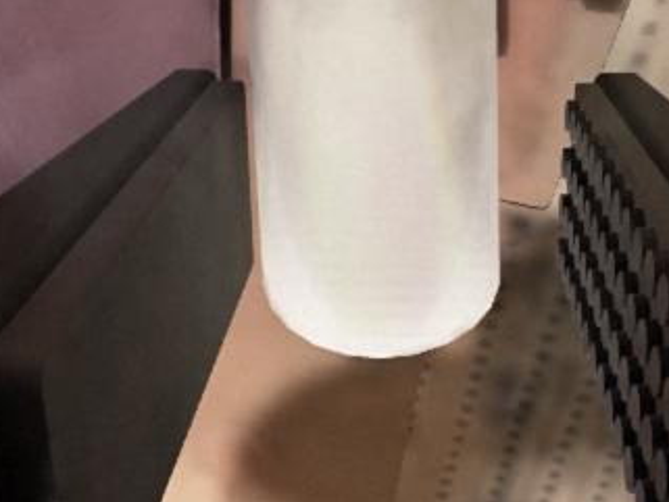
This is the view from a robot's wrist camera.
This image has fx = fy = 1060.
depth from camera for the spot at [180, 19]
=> 12.2 cm
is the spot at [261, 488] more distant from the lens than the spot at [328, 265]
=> Yes
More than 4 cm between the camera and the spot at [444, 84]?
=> Yes
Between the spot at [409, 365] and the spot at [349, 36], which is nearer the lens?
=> The spot at [349, 36]
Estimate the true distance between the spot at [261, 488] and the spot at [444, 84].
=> 12.8 cm
